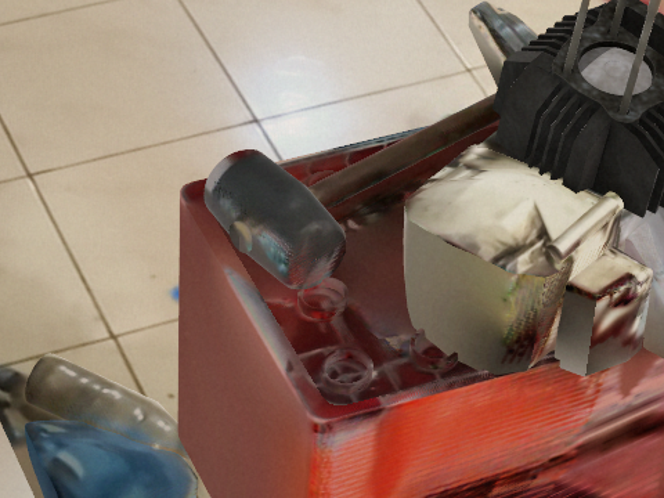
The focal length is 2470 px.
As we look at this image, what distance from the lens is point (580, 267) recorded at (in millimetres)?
1690

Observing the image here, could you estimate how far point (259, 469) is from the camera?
6.013 ft

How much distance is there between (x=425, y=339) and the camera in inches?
69.13

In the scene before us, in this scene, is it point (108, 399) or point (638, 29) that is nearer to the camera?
point (638, 29)

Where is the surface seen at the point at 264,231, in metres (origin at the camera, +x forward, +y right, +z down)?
(1.756, -0.048, -0.012)

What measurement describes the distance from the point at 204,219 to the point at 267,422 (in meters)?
0.162

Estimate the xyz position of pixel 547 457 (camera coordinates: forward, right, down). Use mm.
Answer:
(1801, 157, 152)

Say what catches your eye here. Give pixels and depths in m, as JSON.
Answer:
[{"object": "plastic bottle", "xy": [83, 401], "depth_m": 2.707}]

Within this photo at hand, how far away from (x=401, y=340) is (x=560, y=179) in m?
0.162

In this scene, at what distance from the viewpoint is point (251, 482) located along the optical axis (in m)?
1.862

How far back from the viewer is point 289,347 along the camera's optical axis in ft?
5.689

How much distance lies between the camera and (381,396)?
1.702m

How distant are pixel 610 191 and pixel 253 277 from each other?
27.3 cm

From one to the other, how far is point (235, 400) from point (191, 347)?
9.4cm

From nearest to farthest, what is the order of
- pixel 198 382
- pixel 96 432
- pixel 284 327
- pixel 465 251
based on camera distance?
pixel 465 251, pixel 284 327, pixel 198 382, pixel 96 432

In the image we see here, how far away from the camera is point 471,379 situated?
1.717 metres

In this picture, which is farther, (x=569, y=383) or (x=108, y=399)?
(x=108, y=399)

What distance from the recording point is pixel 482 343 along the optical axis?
5.587 feet
